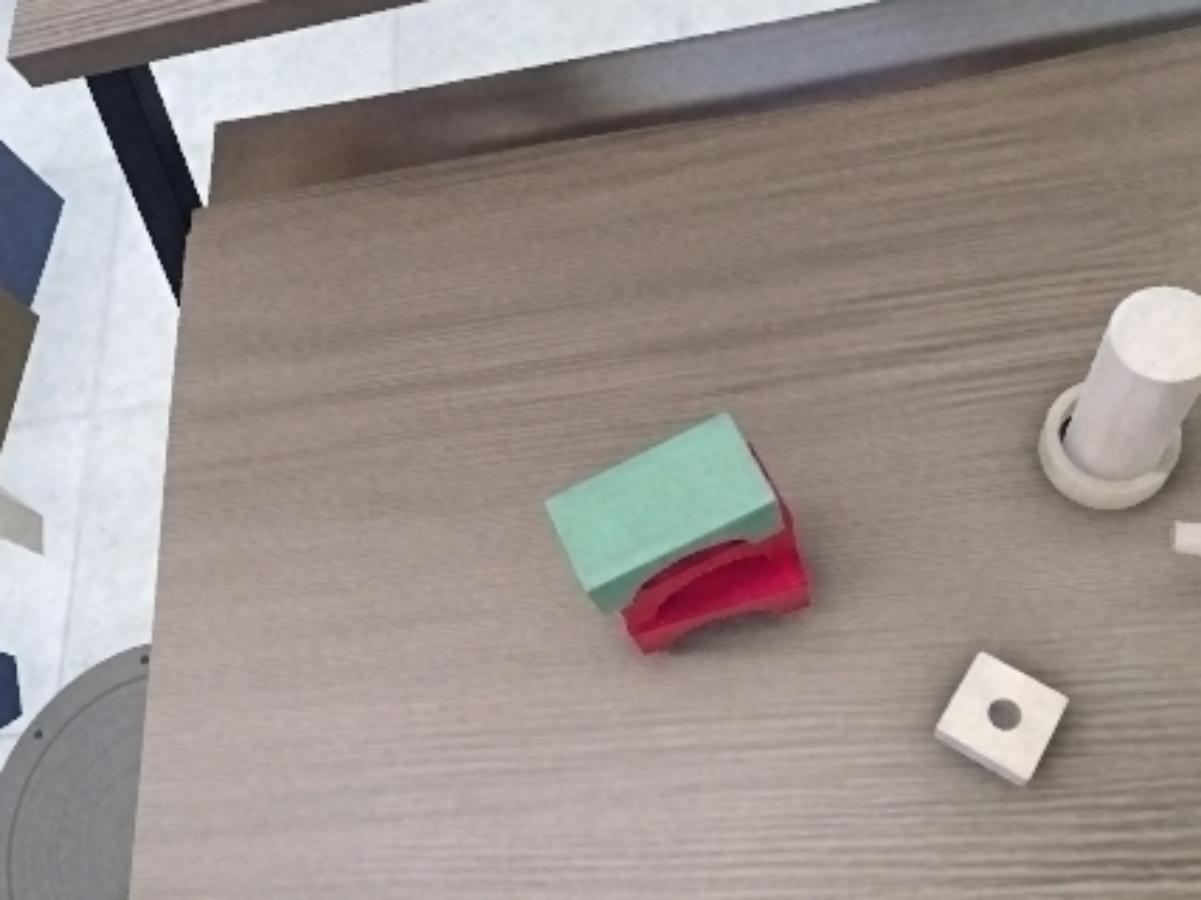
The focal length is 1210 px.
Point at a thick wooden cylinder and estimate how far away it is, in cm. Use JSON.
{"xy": [1132, 372], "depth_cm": 33.1}
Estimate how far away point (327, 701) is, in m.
0.443
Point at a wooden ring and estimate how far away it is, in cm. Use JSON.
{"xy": [1075, 485], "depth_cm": 39.9}
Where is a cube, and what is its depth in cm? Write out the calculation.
Pixel: (1022, 715)
Edges: (978, 761), (1025, 675)
Apparent size = √((1025 − 978)² + (761 − 675)²) = 98 px
Actual size ≈ 3.1 cm
Distance from the camera = focal length × actual size ÷ apparent size = 1210 × 3.1 ÷ 98 = 38.3 cm
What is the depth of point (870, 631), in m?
0.410
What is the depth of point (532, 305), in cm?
48.9
